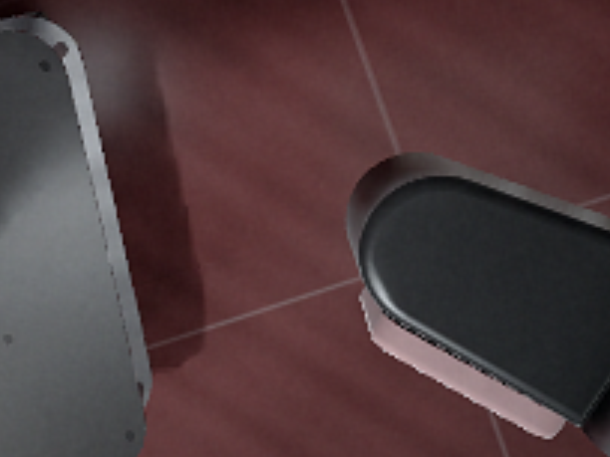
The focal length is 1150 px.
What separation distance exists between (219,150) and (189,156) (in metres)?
0.047

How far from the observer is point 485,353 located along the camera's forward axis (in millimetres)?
118

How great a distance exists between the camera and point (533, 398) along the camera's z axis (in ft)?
0.391

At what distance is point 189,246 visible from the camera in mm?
1817

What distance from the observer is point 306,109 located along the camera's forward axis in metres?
1.767

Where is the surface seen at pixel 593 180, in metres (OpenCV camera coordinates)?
(0.413, -0.073, 1.831)

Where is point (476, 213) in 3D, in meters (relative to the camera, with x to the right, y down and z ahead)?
(0.016, -0.002, 0.115)

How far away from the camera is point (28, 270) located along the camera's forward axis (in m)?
1.400

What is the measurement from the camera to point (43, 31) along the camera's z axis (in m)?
1.460

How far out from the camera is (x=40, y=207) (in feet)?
4.522

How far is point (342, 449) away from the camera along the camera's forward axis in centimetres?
193.4

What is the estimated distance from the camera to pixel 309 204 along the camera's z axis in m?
1.811

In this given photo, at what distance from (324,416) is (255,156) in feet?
1.458

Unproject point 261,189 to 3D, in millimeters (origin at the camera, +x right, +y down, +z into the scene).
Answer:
(-68, -60, 1798)
